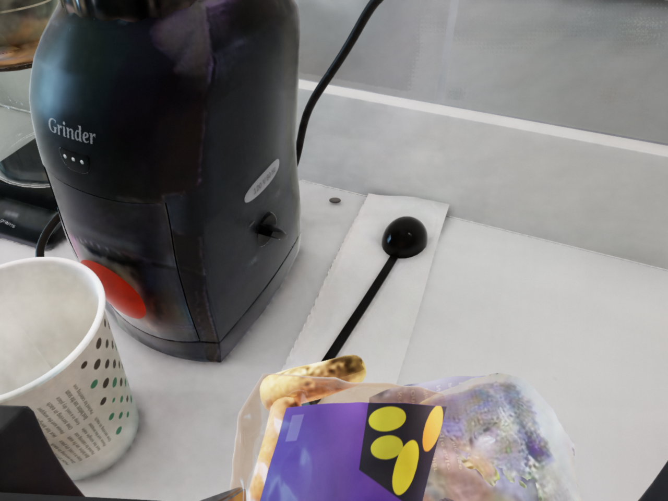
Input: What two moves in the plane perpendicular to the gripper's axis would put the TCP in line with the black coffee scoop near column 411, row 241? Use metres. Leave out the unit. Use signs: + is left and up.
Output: (-0.05, -0.02)
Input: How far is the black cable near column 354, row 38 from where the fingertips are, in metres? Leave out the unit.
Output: 0.29
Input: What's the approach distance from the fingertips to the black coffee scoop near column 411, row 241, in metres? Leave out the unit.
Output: 0.28
